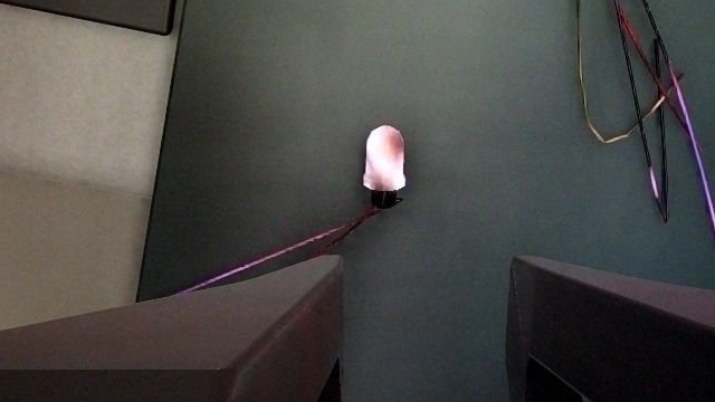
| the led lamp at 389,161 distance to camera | 16.1 cm |
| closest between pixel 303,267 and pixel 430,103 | pixel 303,267 |
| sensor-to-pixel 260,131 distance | 16.7 cm |
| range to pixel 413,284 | 17.8 cm |
